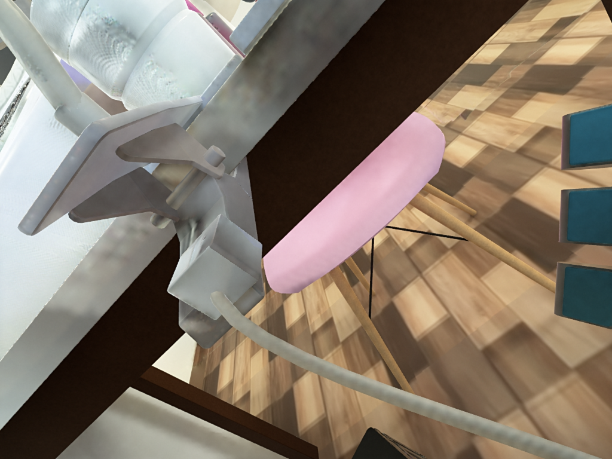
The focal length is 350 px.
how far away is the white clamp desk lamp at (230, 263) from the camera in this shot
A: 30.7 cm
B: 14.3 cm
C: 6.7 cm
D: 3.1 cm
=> C
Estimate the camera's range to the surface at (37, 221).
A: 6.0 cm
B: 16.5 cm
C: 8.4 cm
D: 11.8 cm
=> A
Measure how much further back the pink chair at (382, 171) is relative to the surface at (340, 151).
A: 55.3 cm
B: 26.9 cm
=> A
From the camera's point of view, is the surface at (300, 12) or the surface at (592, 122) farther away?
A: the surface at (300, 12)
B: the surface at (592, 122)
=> B
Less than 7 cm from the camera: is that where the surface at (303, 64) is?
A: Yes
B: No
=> B
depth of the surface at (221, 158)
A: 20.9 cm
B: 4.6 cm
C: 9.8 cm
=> C
